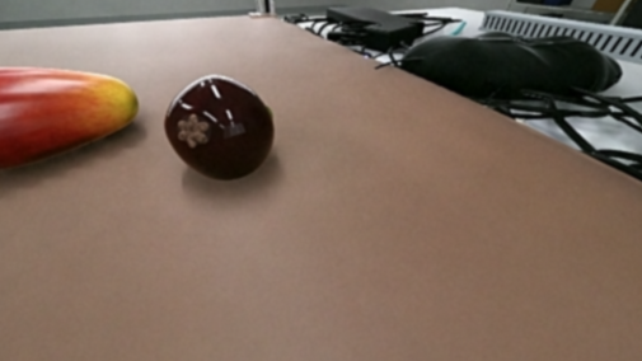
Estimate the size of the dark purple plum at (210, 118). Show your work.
Actual span ≈ 6.1 cm
Opposite edges: (182, 90), (259, 167)
Span in pixels = √((259 − 182)² + (167 − 90)²) = 109 px
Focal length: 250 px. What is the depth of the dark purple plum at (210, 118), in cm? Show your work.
Distance from the camera = focal length × actual span / span in pixels = 250 × 6.1 / 109 = 14.0 cm
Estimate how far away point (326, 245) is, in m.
0.12
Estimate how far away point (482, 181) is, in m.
0.16
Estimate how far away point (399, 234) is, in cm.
12.5
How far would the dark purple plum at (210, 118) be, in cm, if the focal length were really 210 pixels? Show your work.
Distance from the camera = focal length × actual span / span in pixels = 210 × 6.1 / 109 = 11.8 cm
